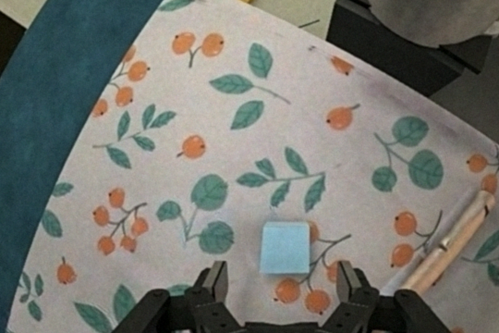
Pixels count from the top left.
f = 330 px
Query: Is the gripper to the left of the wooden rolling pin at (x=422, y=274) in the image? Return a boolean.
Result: true
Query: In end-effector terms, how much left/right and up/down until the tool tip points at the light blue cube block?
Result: right: 0.004 m, then up: 0.007 m
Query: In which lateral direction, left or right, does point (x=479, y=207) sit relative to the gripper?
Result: right
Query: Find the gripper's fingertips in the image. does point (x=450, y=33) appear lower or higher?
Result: higher
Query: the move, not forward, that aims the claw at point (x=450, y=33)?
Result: right: 0.151 m, then up: 0.173 m
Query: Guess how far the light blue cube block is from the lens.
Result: approximately 0.224 m
